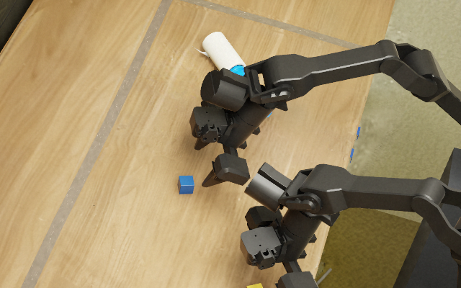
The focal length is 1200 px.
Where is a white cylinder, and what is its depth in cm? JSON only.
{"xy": [225, 50], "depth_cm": 241.5}
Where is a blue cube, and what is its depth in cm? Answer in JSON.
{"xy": [187, 184], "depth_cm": 219.4}
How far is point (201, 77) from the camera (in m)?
2.423
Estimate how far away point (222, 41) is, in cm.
243.0
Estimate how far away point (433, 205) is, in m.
1.734
